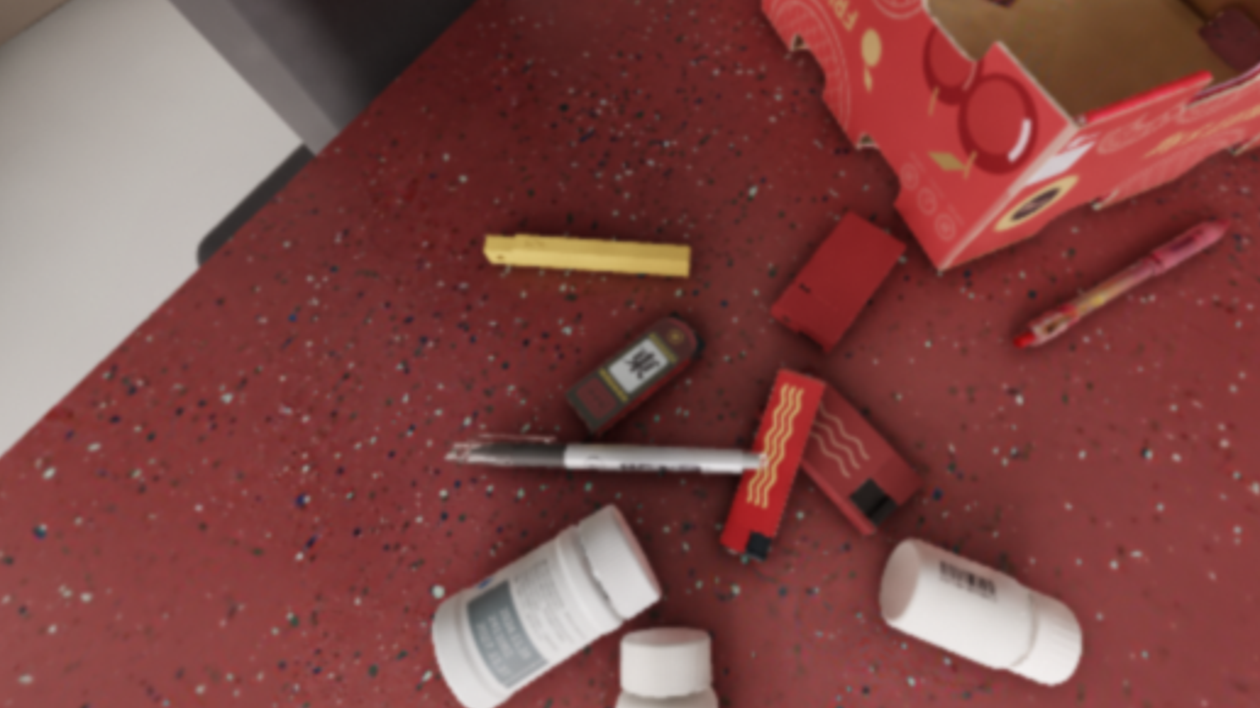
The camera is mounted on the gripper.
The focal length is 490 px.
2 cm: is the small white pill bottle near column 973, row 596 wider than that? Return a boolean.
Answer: true
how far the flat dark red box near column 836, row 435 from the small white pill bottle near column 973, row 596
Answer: 3.0 in
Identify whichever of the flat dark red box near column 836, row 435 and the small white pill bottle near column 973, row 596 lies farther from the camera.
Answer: the flat dark red box
